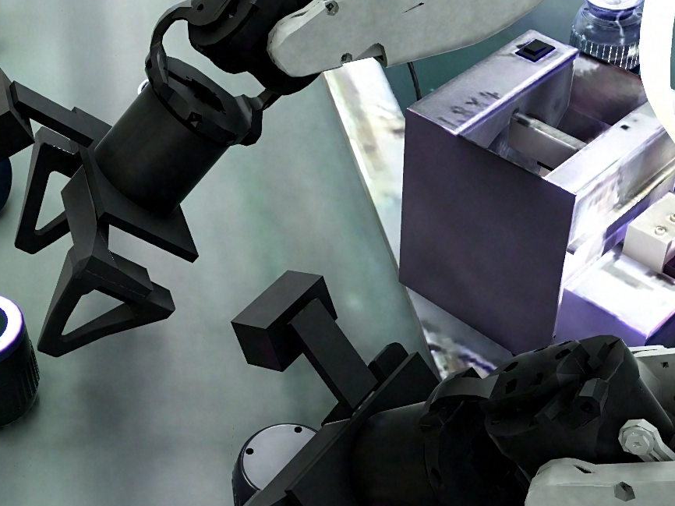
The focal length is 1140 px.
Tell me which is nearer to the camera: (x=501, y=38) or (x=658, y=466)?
(x=658, y=466)

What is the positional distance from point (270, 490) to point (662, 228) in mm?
281

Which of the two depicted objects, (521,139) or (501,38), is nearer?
(521,139)

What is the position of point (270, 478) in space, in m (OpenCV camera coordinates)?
(-0.034, 0.115, 0.579)

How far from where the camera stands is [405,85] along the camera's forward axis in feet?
3.137

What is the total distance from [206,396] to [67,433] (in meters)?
0.087

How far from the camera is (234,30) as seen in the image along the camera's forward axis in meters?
0.571

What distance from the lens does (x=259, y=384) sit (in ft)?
2.337

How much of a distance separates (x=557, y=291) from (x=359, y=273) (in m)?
0.169

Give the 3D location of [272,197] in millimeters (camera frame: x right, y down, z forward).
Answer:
(-49, -41, 851)

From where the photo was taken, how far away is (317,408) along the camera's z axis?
0.698m

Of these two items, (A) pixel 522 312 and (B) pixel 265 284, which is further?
(B) pixel 265 284

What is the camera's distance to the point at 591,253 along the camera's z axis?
0.670 metres

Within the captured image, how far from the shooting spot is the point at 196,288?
2.552 ft

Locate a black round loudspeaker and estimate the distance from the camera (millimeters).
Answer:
(0, 368), 651 millimeters

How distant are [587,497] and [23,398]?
39.3cm

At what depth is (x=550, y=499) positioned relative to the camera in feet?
1.321

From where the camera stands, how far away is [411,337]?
74.3 cm
